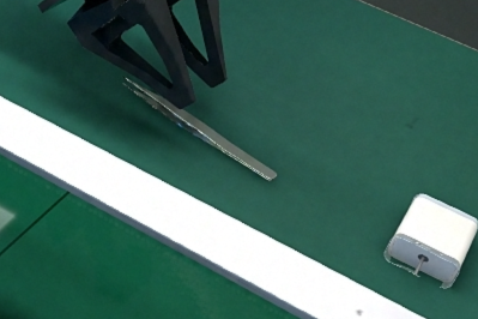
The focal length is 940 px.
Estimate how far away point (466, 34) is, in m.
2.206
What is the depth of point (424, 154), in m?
0.628
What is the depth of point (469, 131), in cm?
65.4
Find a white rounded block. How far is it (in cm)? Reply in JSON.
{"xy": [433, 224], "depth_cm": 54.7}
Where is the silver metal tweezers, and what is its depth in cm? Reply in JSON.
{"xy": [191, 121], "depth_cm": 60.7}
